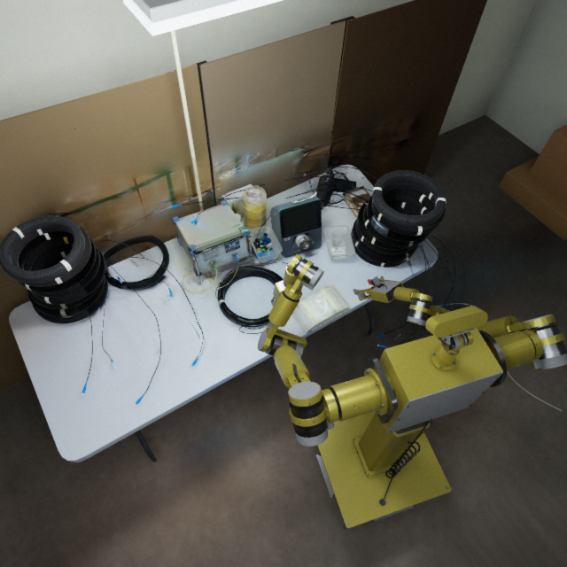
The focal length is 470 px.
[request] Say the depth of the point at column 452, row 66. In centimeters, please. Format: JSON
[reply] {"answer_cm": 258}
[request] In this image, which is closer: the point at column 8, row 166 or the beige electronic test instrument at column 220, row 236? Format: JSON
[reply] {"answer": "point at column 8, row 166"}
[request] How far away does the point at column 281, row 552 sit from the point where this was shot, in centimeters? Format: JSON
[reply] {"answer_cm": 216}
[request] Range to the dark grey machine at column 299, row 219, in centimeters? Format: JSON
[reply] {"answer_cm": 209}
